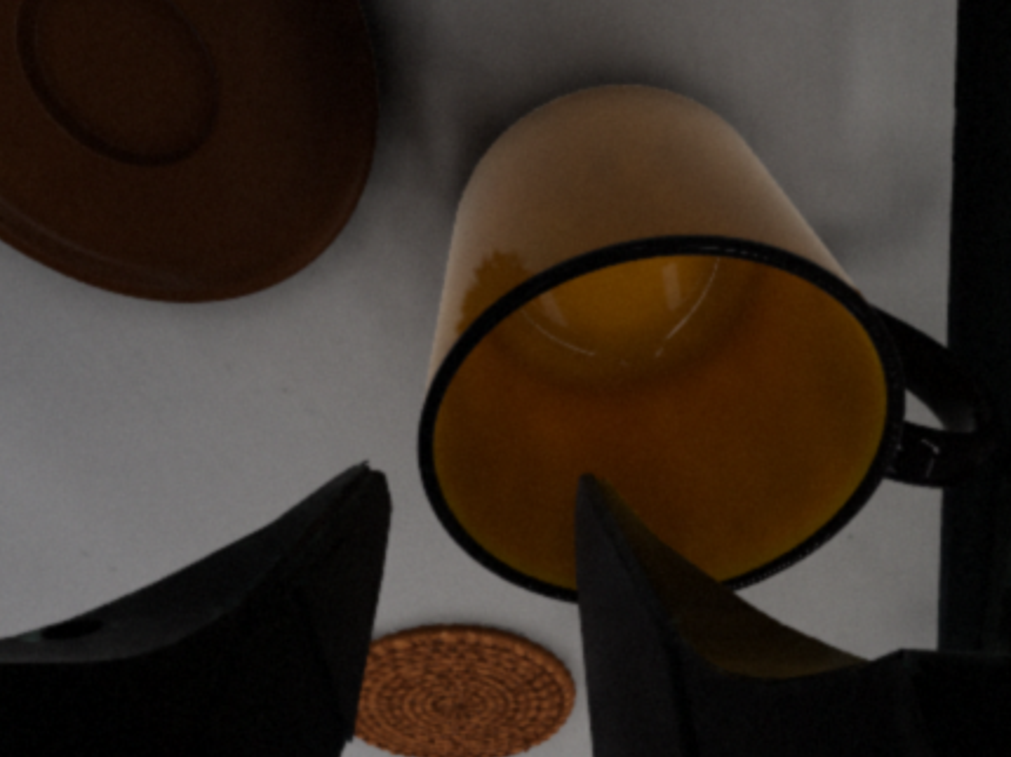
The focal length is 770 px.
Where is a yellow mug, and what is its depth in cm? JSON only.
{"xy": [645, 370], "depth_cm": 22.5}
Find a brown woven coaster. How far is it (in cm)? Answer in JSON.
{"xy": [414, 704], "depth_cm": 34.7}
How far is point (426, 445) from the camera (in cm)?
13.9
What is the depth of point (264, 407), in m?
0.24
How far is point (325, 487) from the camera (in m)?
0.12
